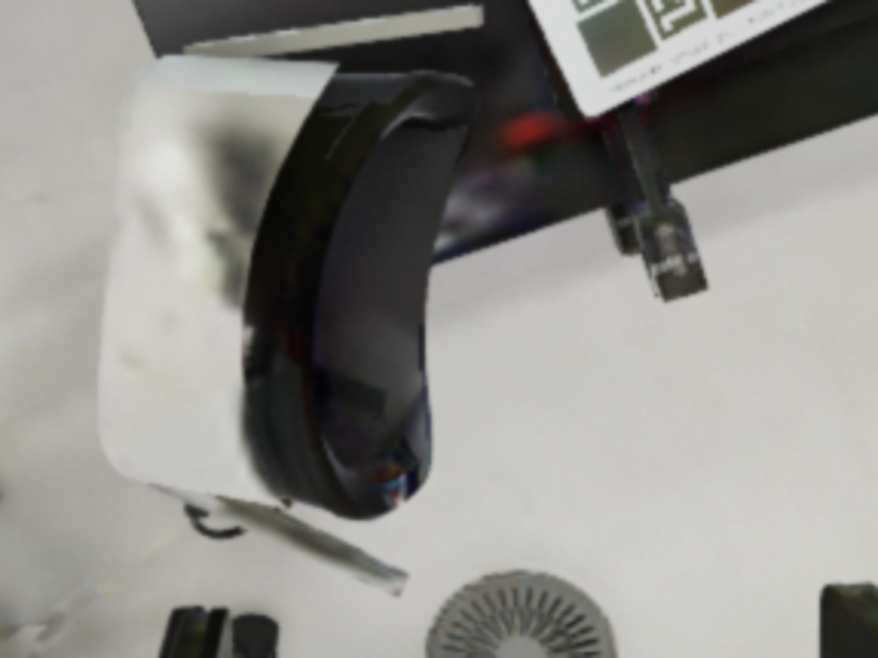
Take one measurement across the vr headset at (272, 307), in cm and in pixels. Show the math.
Physical span ≈ 18.1 cm
Edges: (242, 529), (310, 28)
Span in the image = √((310 − 242)² + (529 − 28)²) = 506 px
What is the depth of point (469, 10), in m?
0.34
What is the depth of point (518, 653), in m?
1.30
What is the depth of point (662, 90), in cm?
39.5
